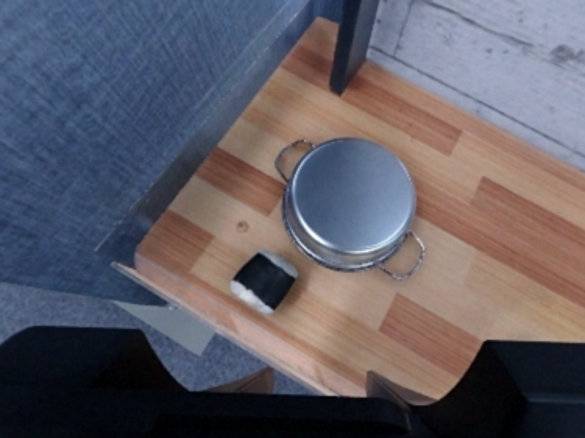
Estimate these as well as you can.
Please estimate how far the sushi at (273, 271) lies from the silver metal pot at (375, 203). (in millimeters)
Roughly 80 millimeters.
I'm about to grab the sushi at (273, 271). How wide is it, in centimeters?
Roughly 3.1 centimeters.
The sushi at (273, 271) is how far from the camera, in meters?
Roughly 0.188 meters.
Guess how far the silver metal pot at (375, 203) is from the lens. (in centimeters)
Roughly 20.8 centimeters.
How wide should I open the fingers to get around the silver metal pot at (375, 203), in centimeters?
Roughly 9.4 centimeters.
